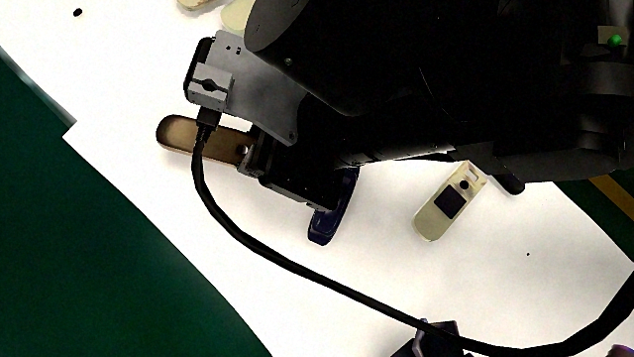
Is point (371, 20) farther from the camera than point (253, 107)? nope
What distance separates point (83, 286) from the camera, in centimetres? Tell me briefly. 31.8 cm or so.
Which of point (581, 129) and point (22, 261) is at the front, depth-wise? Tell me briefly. The nearer one is point (581, 129).
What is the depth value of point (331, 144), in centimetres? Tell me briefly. 22.5 cm or so.
